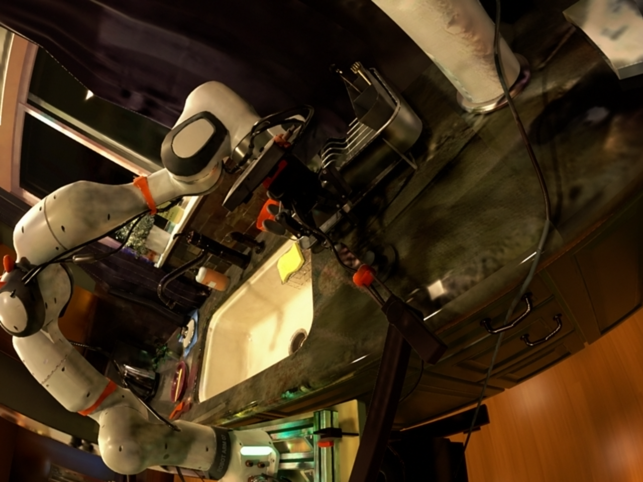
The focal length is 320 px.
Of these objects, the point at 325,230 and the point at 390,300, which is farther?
the point at 325,230

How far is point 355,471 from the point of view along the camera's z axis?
29.1cm

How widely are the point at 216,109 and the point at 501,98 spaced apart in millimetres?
489

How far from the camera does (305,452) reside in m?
0.552

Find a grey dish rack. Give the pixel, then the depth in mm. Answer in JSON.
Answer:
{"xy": [361, 171], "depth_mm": 582}

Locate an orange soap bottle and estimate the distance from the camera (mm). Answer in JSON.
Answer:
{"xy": [211, 278], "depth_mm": 1149}

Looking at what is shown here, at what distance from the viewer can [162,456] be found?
0.463m

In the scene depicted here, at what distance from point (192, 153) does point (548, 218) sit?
492mm

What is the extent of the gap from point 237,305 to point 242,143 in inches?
34.49

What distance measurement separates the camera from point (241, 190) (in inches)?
17.17

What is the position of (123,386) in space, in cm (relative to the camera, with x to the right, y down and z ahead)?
(-114.6, 84.4, 143.8)

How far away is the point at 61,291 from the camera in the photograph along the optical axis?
428 mm

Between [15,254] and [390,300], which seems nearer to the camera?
[390,300]

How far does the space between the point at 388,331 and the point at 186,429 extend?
1.691 feet

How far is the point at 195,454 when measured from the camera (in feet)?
1.702

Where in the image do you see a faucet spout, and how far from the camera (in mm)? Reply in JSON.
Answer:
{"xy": [165, 298], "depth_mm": 930}

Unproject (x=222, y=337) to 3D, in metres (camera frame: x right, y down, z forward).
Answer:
(-0.419, 0.409, 1.253)

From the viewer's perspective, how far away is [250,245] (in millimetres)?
1045

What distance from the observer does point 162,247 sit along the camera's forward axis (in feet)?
3.788

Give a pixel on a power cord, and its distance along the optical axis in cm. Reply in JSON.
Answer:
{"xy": [540, 248], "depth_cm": 31.9}
